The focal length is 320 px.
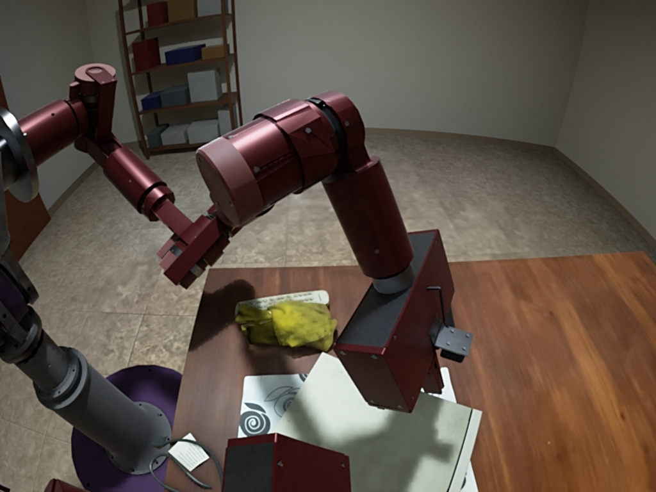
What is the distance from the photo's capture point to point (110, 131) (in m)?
0.508

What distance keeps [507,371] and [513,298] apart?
0.623 ft

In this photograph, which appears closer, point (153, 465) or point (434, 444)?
point (434, 444)

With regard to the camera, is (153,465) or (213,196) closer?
(213,196)

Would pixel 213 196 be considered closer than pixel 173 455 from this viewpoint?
Yes

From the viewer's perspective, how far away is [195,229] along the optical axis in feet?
1.572

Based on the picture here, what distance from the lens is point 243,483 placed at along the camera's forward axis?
0.146 meters

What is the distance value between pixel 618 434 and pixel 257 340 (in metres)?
0.700

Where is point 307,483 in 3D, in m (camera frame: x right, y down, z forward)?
(-0.012, 0.143, 0.156)

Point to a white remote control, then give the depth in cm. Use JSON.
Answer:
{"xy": [266, 303], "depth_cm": 57.2}

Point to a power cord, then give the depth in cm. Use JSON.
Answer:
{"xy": [188, 451], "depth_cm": 36.9}

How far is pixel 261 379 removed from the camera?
477 millimetres

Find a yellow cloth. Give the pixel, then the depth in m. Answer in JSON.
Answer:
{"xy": [266, 330], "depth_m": 0.519}

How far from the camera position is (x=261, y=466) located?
149 mm

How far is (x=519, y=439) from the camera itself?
0.383m

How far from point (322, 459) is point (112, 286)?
1952mm

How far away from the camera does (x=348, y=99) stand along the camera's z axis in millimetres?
196

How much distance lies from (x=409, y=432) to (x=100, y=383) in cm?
66.1

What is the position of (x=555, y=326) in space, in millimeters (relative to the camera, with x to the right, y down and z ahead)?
(484, 171, 550)

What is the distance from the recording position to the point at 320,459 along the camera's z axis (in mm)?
179
